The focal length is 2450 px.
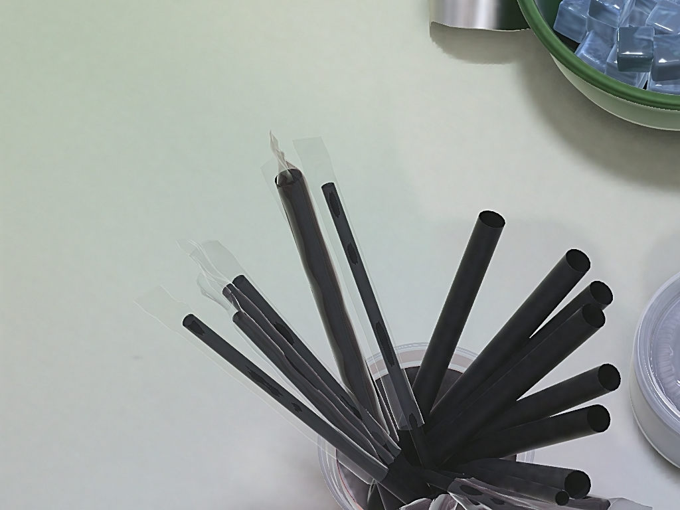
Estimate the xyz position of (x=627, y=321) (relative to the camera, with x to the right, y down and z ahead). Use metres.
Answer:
(0.141, 0.033, 1.204)

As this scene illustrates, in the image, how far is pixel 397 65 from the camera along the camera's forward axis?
1274 mm

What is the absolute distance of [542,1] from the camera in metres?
1.27

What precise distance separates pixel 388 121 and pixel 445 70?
4.2cm

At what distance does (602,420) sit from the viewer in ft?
3.38

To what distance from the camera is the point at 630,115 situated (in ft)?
4.02

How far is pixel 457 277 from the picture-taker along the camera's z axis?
1.07 meters

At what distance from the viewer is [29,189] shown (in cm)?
125.0

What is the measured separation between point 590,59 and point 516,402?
0.24 metres

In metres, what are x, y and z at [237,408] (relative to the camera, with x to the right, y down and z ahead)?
(-0.050, 0.074, 1.191)

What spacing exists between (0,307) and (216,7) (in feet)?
0.66

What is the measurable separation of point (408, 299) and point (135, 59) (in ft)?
0.66

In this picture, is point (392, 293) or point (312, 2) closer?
point (392, 293)

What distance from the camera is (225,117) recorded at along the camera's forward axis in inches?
49.78

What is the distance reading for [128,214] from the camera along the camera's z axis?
4.073ft

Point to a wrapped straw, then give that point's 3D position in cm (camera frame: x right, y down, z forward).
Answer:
(470, 489), at (5.8, 10.3, 108.3)

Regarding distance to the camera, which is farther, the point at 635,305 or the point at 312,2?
the point at 312,2
